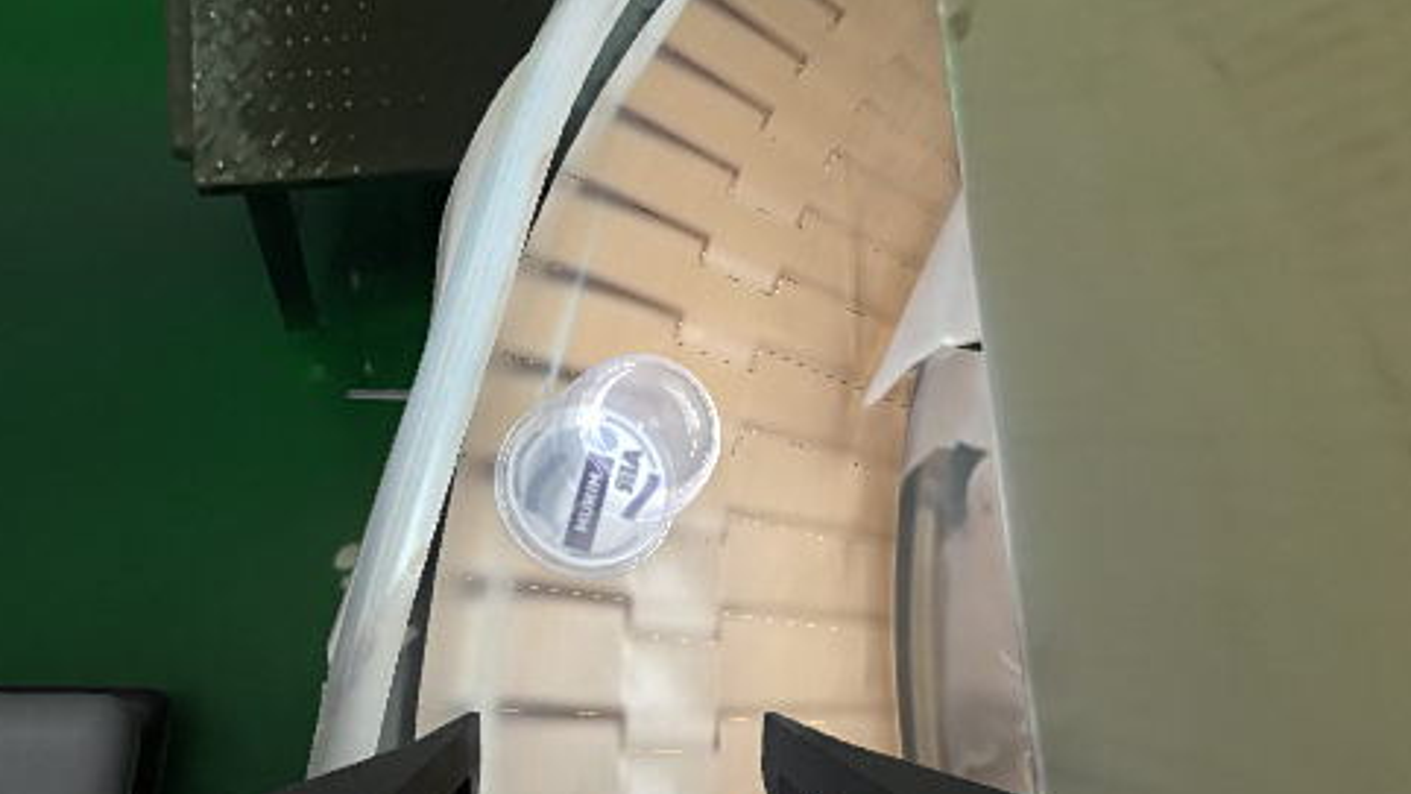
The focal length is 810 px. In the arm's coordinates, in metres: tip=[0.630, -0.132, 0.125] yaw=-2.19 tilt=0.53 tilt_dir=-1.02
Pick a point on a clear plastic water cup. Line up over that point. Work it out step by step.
Clear plastic water cup: at (622, 476)
Where the gripper would land: (543, 716)
Error right in the image ≈ 0.007 m
Error up in the image ≈ 0.064 m
Image right, in the arm's axes = (cos(yaw), sin(yaw)) = (cos(-2.19), sin(-2.19)) = (-0.580, -0.814)
Image up, in the arm's axes = (-sin(yaw), cos(yaw)) = (0.814, -0.580)
Move = error right × image right + error up × image up = 0.007 × (-0.580, -0.814) + 0.064 × (0.814, -0.580) = (0.048, -0.043) m
Goal = tip + move = (0.630, -0.132) + (0.048, -0.043) = (0.678, -0.175) m
Distance to move = √(0.048² + (-0.043)²) = 0.064 m
Already lined up (within 0.02 m)? 0.064 ≥ 0.02, so no
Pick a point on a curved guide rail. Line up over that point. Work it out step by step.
Curved guide rail: at (478, 271)
Where the gripper would land: (543, 716)
Error right in the image ≈ -0.032 m
Error up in the image ≈ 0.131 m
Image right, in the arm's axes = (cos(yaw), sin(yaw)) = (cos(-2.19), sin(-2.19)) = (-0.580, -0.814)
Image up, in the arm's axes = (-sin(yaw), cos(yaw)) = (0.814, -0.580)
Move = error right × image right + error up × image up = -0.032 × (-0.580, -0.814) + 0.131 × (0.814, -0.580) = (0.125, -0.050) m
Goal = tip + move = (0.630, -0.132) + (0.125, -0.050) = (0.755, -0.182) m
Distance to move = √(0.125² + (-0.050)²) = 0.135 m
Already lined up (within 0.02 m)? 0.135 ≥ 0.02, so no
